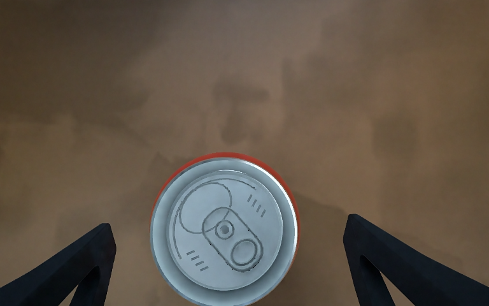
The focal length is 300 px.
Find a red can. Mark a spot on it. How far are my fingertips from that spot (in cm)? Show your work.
Where the fingertips would meet: at (230, 231), depth ≈ 11.6 cm
Red can: at (232, 199), depth ≈ 11.8 cm
Ahead = object depth - fingertip depth = 11.8 - 11.6 = 0.2 cm
Right of the fingertips ≈ 0.1 cm
Down from the fingertips ≈ -1.2 cm
Straight-line distance = √(ahead² + right² + down²) = √(0.2² + 0.1² + (-1.2)²) = 1.2 cm
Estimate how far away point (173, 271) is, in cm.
11.3
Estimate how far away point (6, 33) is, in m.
0.248
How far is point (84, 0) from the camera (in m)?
0.256
